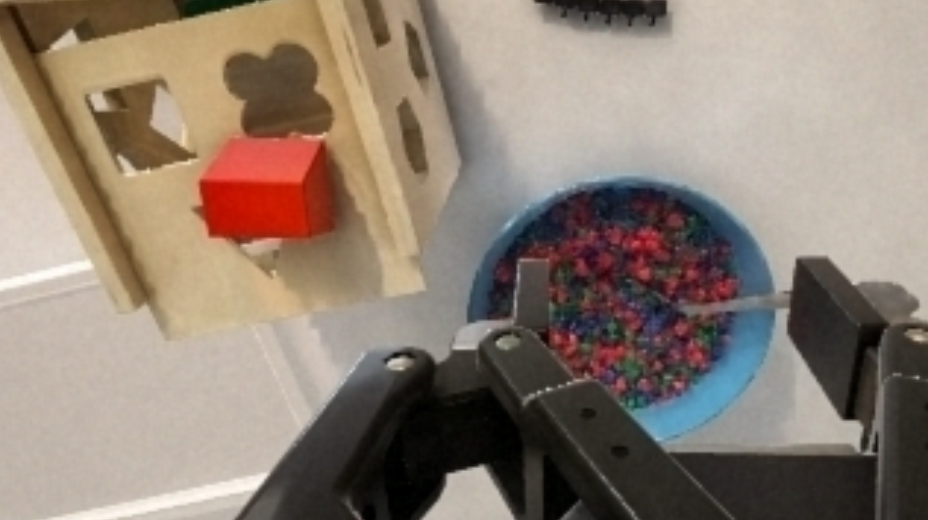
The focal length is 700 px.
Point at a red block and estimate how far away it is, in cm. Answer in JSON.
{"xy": [256, 192], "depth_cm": 26.5}
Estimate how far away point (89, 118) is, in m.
0.28
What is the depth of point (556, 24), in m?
0.40
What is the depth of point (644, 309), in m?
0.43
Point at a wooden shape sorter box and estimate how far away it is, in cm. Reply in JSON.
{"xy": [353, 36], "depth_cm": 26.2}
